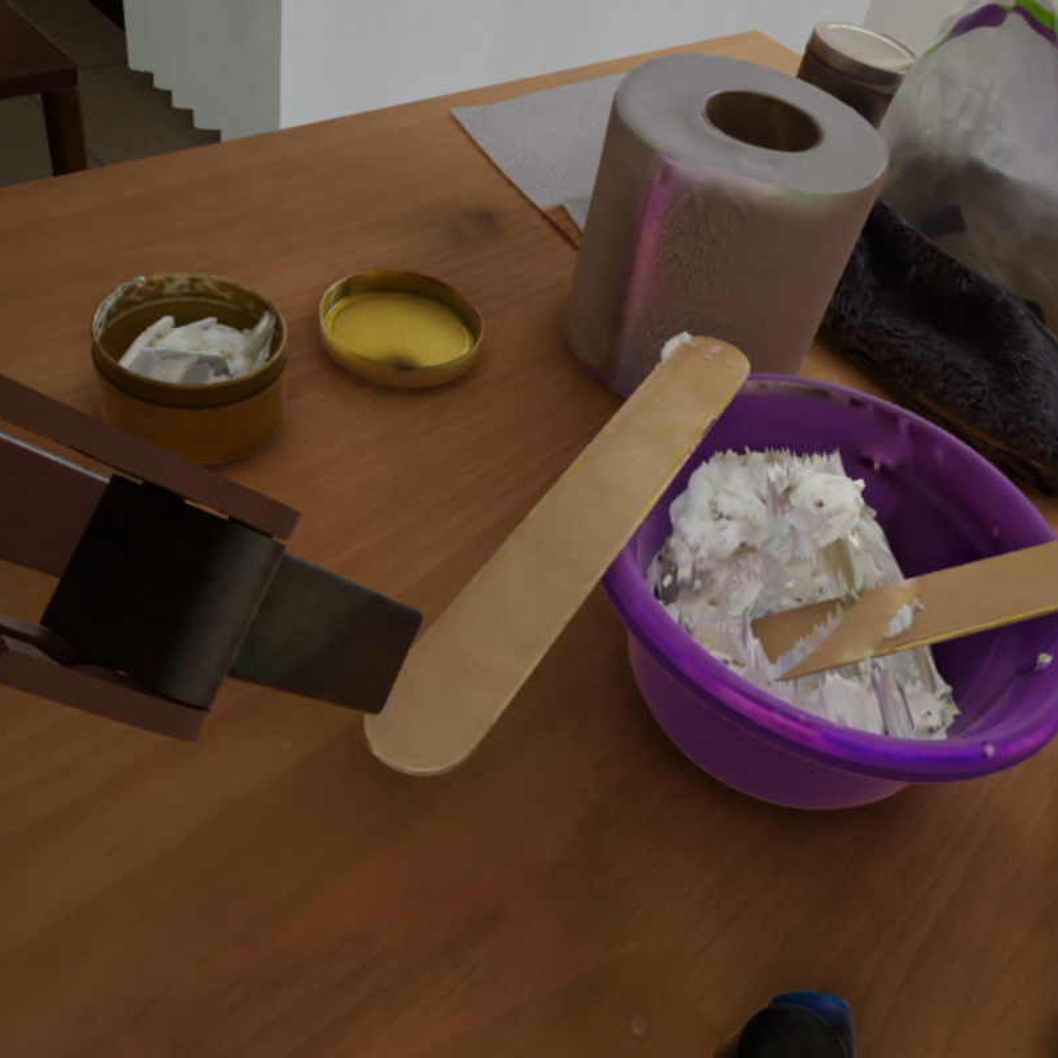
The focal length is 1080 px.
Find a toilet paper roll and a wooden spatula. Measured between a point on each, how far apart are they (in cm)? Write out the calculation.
Toilet paper roll: at (784, 165), depth ≈ 38.6 cm
Wooden spatula: at (692, 380), depth ≈ 35.9 cm
Offset in the image plane ≈ 8.8 cm
Depth offset = 38.6 − 35.9 = 2.7 cm
Distance = √(offset in the image plane² + depth offset²) = √(8.8² + 2.7²) = 9.2 cm
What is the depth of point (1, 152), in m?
1.737
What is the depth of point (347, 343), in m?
0.432
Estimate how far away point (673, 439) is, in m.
0.335
